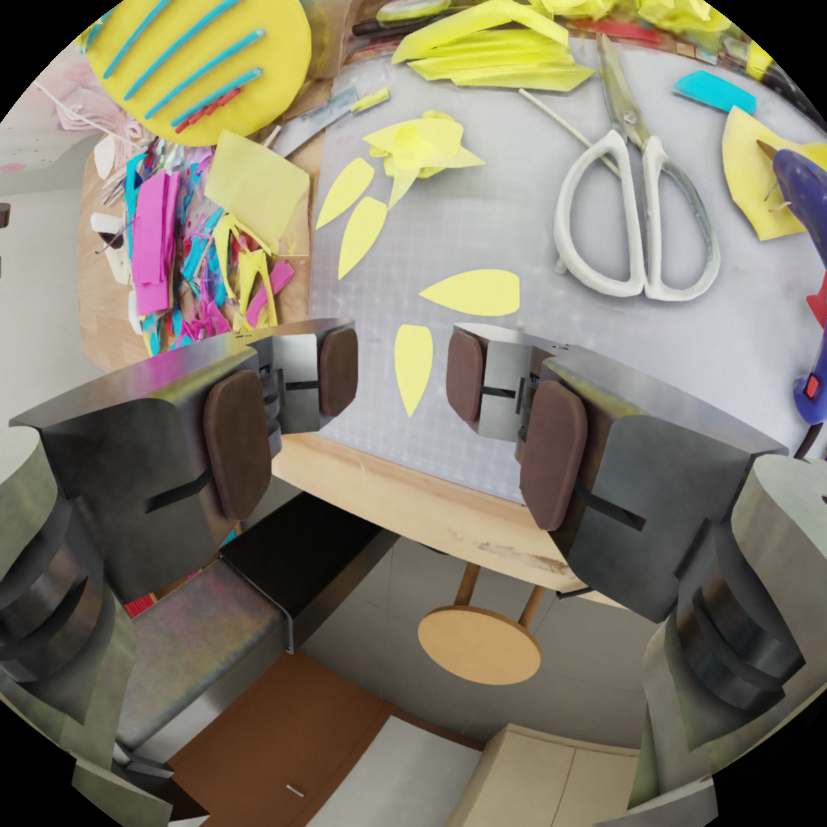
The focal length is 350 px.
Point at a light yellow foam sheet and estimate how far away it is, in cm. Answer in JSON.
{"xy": [269, 207], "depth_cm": 21.9}
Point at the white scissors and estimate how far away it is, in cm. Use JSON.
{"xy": [630, 121], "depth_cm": 10.5}
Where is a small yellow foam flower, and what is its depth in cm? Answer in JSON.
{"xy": [403, 176], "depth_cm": 15.3}
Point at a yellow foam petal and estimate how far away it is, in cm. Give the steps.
Position in the image: (415, 345)
Endpoints: (413, 325), (413, 411)
Size in pixels = 411 - 325 = 86 px
Actual size ≈ 5.4 cm
Distance = focal length · actual size / size in pixels = 350 · 5.4 / 86 = 22.0 cm
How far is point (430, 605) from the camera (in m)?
1.362
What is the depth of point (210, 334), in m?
0.302
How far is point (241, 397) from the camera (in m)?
0.063
